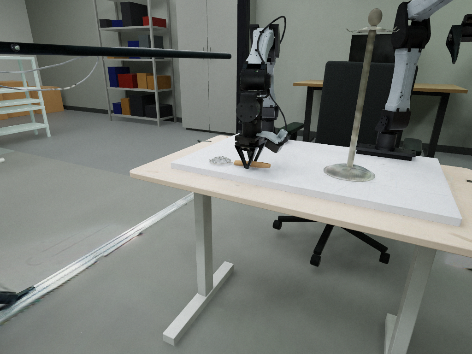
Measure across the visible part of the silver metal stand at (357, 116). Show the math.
Physical size ≈ 44.6 cm
Endpoints: (347, 181), (376, 8)
Apparent size = √((376 - 347)² + (181 - 8)²) = 175 px
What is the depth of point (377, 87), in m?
1.570
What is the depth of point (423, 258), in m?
0.803
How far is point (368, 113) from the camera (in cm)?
162.9
